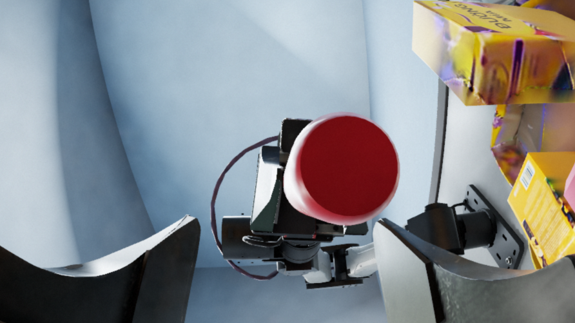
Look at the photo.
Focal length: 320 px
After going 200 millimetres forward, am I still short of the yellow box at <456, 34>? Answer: no
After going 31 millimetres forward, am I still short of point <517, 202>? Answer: yes
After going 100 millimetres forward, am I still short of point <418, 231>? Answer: yes
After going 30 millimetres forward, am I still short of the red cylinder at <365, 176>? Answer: no
